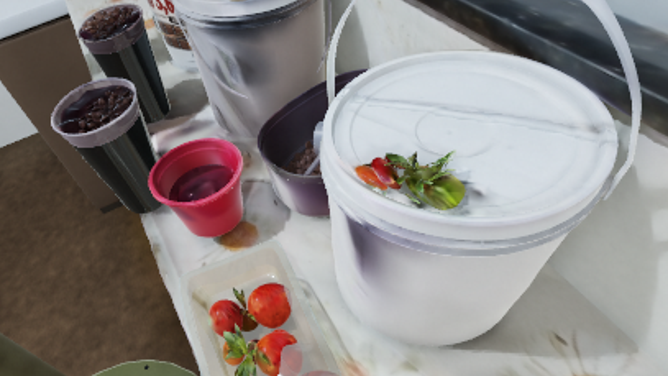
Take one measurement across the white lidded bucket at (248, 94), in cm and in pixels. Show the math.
Real span ≈ 17.1 cm
Opposite edges: (198, 69), (328, 44)
Span in pixels = √((328 − 198)² + (69 − 44)²) = 132 px
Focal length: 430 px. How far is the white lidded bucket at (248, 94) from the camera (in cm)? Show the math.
Depth = focal length × real span / span in pixels = 430 × 17.1 / 132 = 55.7 cm
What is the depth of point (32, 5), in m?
1.40
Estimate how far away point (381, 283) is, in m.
0.33
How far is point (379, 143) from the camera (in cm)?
29.9
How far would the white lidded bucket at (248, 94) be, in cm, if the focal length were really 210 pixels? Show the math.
Depth = focal length × real span / span in pixels = 210 × 17.1 / 132 = 27.2 cm
